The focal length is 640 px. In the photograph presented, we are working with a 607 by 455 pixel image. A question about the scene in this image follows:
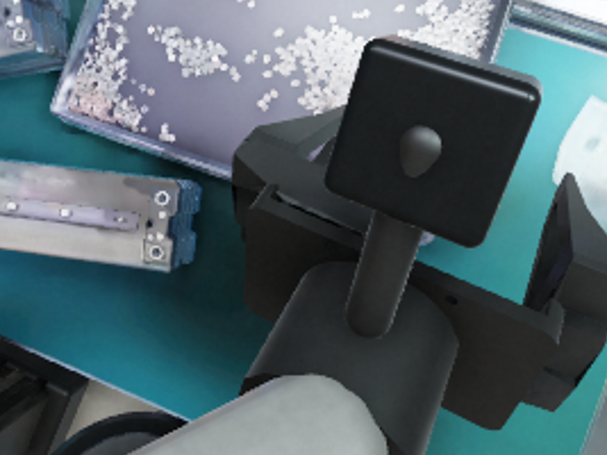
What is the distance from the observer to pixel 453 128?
15.1 cm

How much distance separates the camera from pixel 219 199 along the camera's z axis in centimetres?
43.3

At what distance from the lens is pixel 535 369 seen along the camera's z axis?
21.2 centimetres

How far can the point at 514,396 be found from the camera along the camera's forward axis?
0.23 meters

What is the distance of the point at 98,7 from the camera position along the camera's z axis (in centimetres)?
41.3

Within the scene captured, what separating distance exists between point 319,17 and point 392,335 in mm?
273

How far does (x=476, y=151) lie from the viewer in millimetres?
151

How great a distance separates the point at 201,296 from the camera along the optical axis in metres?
0.44

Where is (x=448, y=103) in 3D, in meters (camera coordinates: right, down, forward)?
(0.033, -0.030, 0.149)

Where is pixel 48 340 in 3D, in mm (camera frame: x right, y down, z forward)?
(-179, 75, 446)

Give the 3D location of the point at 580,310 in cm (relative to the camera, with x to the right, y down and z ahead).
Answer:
(8.9, 2.4, 22.8)

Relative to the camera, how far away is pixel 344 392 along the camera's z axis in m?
0.18

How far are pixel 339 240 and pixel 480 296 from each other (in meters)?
0.04

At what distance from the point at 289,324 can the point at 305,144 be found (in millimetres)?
72

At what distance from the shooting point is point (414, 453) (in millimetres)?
194
